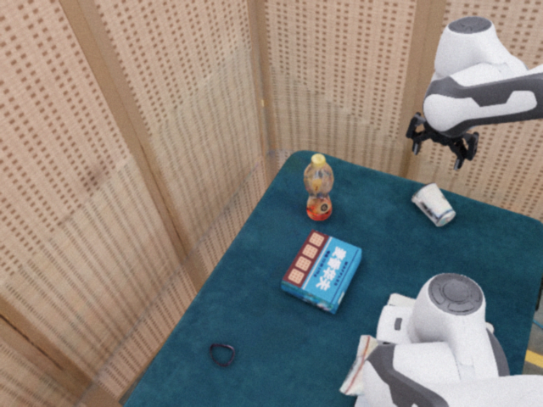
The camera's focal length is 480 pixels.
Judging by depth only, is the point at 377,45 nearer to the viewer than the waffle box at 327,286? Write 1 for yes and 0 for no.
0
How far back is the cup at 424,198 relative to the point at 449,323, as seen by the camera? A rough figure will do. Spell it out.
Twenty-three inches.
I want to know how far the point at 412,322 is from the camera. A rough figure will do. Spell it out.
Twenty-nine inches.
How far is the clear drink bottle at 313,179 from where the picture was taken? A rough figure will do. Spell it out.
Forty-five inches.
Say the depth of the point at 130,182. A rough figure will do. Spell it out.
Fifty-one inches.
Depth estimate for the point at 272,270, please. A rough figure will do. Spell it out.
Forty-seven inches.
